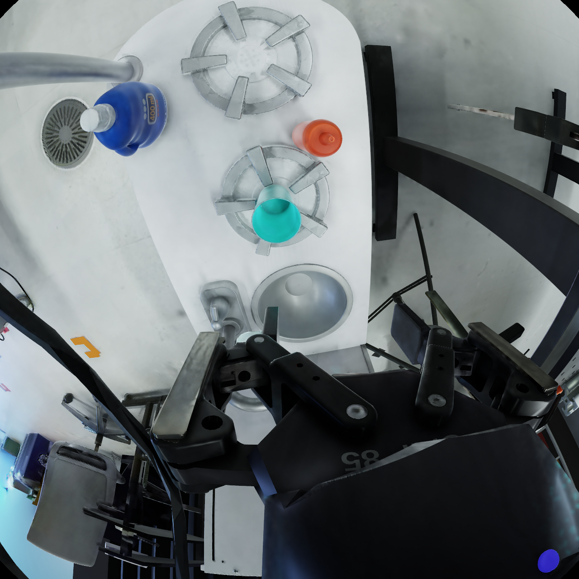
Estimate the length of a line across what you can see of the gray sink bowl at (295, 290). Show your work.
Real span ≈ 16.3 cm
Edge pixels: (252, 315), (351, 290)
Span in the image = √((351 − 252)² + (315 − 290)²) = 102 px
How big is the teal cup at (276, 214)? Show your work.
Real span ≈ 4.8 cm
Edge pixels: (255, 206), (301, 224)
Span in the image = √((301 − 255)² + (224 − 206)²) = 49 px
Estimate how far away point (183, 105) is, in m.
0.243
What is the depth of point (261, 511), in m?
0.294
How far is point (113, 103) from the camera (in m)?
0.154
